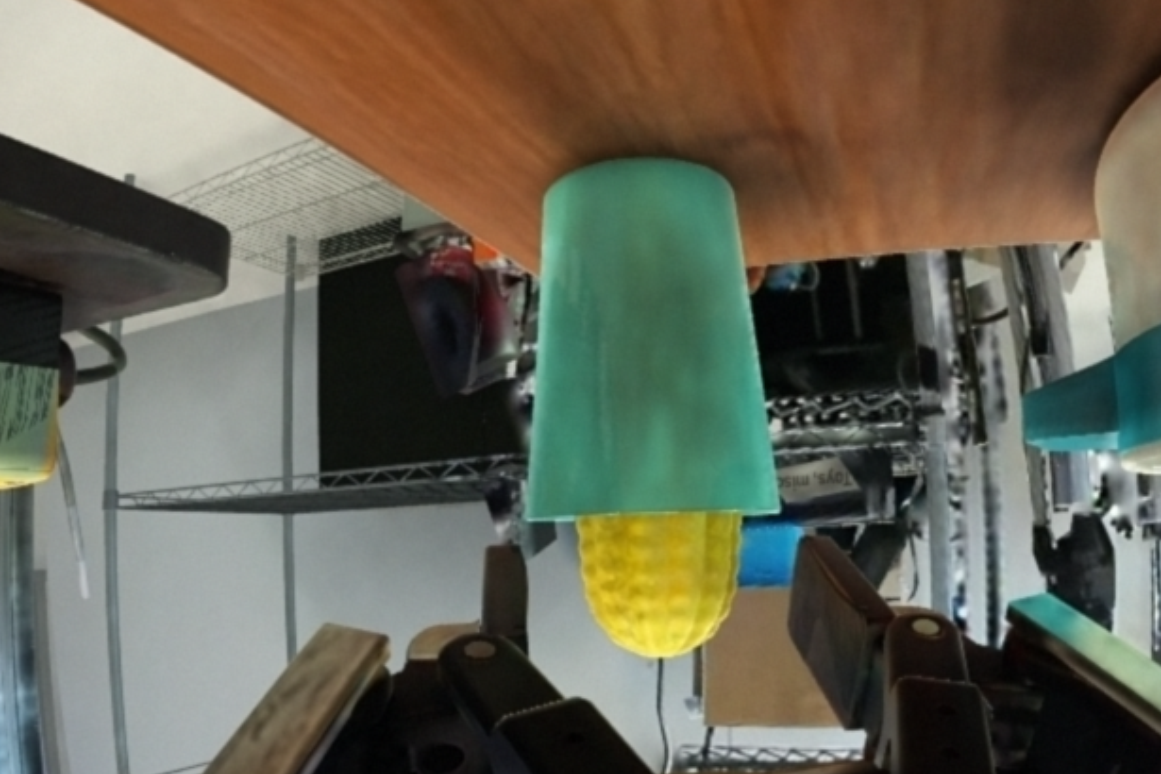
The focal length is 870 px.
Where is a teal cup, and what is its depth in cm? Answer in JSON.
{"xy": [646, 263], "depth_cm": 14.9}
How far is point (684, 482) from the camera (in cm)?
14.4
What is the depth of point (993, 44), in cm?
10.5
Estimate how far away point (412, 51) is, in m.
0.11
